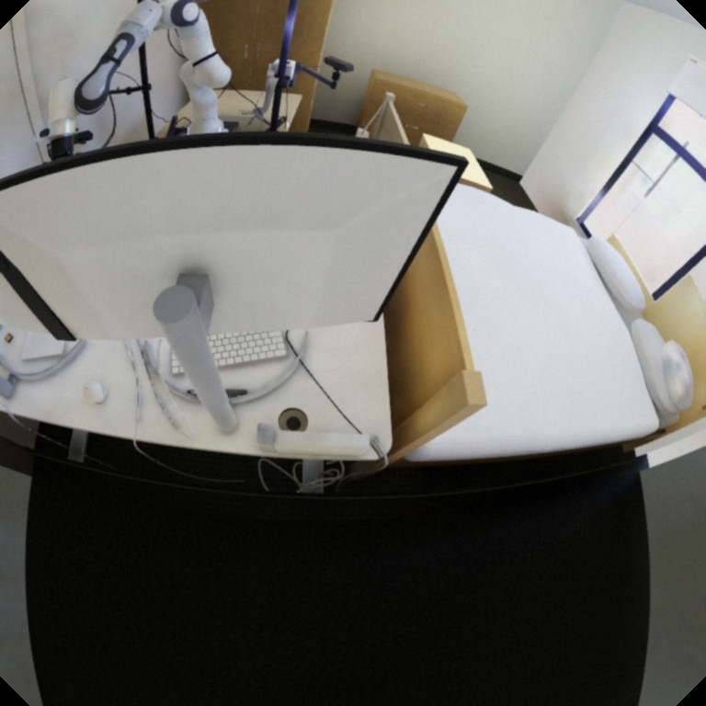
Tell me how far into the scene the monitor at (67,226) sits, measured from the camera. Answer: 9.7 inches.
What's the distance to the white power strip at (306,440) from the camera position? Answer: 24.0 inches.
From where the camera is, is pixel (280,350) the more distant one compared to pixel (74,547)? Yes or no? Answer: No.
what is distance between pixel (280,350) and the monitor at (67,226) Answer: 21.6 inches.
